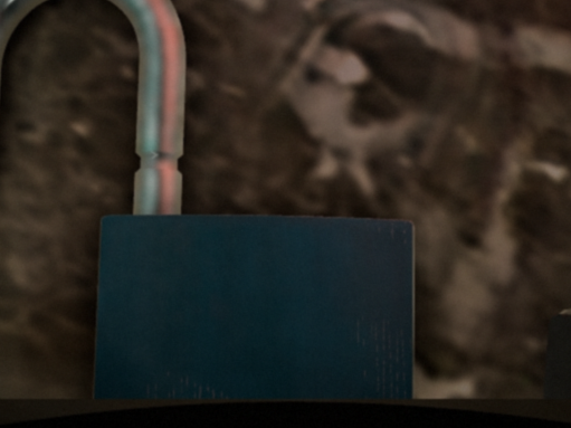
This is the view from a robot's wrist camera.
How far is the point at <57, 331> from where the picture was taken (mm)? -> 116
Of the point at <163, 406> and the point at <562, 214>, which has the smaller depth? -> point at <163, 406>
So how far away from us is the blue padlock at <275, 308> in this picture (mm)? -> 102
